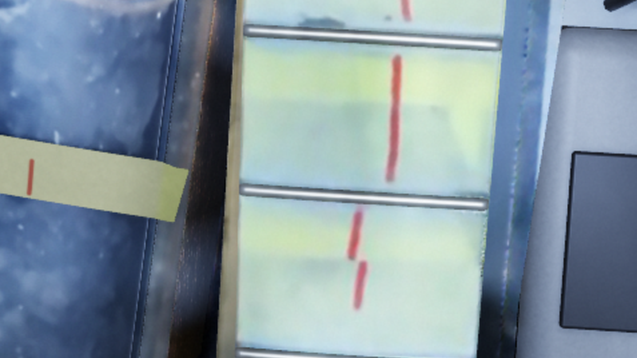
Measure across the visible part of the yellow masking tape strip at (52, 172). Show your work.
Real size ≈ 1.5 cm
Opposite edges: (48, 201), (56, 144)
Size in the image = √((56 − 48)² + (201 − 144)²) = 58 px
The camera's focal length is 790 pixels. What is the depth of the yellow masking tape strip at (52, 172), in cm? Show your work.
Distance = focal length × real size ÷ size in the image = 790 × 1.5 ÷ 58 = 20.4 cm
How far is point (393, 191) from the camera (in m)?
0.143
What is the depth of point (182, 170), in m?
0.200
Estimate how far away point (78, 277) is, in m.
0.215
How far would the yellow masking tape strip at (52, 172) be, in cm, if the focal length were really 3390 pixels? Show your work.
Distance = focal length × real size ÷ size in the image = 3390 × 1.5 ÷ 58 = 87.7 cm
